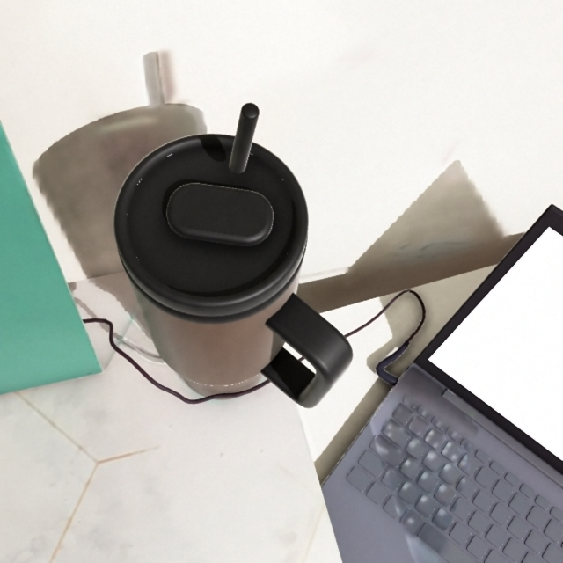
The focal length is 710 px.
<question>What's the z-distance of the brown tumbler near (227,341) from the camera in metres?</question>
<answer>Roughly 0.393 m from the viewpoint.</answer>
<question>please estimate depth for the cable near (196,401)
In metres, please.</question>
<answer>I'd estimate 0.542 m.</answer>
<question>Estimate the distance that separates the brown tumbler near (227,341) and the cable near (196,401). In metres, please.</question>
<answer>roughly 0.164 m</answer>
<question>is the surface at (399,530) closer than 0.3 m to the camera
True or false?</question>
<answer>false</answer>
